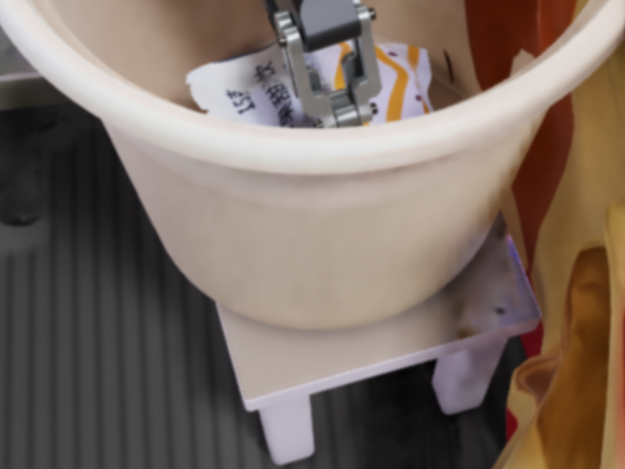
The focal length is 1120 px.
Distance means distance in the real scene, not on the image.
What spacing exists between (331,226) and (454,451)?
0.366m

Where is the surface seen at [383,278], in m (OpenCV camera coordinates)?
(0.035, 0.022, 0.542)

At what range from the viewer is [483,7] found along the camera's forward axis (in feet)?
1.954

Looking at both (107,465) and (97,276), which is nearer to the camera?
(107,465)

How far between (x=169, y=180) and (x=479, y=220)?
0.525 feet

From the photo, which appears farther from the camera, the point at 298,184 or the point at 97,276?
the point at 97,276

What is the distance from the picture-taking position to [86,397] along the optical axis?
80.3 centimetres

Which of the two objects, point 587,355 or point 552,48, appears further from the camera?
point 587,355

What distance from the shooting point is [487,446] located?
779 mm

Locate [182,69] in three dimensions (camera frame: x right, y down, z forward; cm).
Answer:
(-7.7, -9.8, 66.2)

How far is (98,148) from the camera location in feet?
2.917

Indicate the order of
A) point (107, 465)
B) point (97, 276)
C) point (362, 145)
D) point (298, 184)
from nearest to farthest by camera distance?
point (362, 145)
point (298, 184)
point (107, 465)
point (97, 276)

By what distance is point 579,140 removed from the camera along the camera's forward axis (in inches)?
18.63

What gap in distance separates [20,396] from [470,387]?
31.9cm

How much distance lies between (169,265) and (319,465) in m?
0.189

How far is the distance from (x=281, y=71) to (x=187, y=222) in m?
0.116

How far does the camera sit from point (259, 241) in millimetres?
484

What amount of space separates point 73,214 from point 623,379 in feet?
1.883

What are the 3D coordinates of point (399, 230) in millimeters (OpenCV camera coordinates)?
(37, -2, 477)

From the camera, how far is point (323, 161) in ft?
1.200

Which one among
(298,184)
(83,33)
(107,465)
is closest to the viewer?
(298,184)

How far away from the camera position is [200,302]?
2.726 ft

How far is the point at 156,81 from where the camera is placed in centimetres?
63.8
